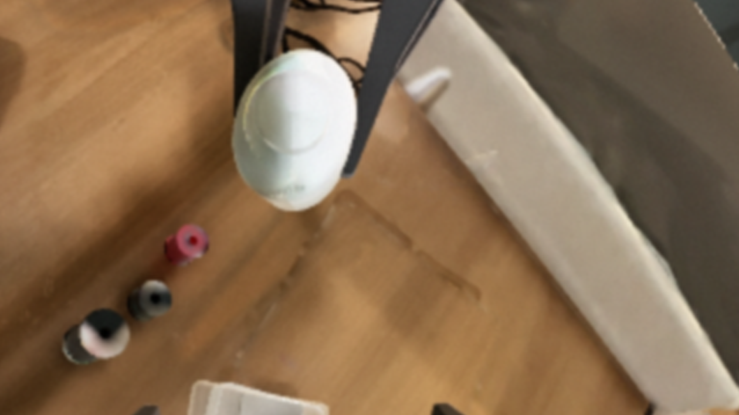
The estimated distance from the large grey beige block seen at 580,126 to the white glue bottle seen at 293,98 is 33.6 centimetres.
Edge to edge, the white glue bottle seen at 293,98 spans 2.6 centimetres.
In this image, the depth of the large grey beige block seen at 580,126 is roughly 39.8 centimetres.
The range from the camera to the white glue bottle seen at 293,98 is 13.1 centimetres.
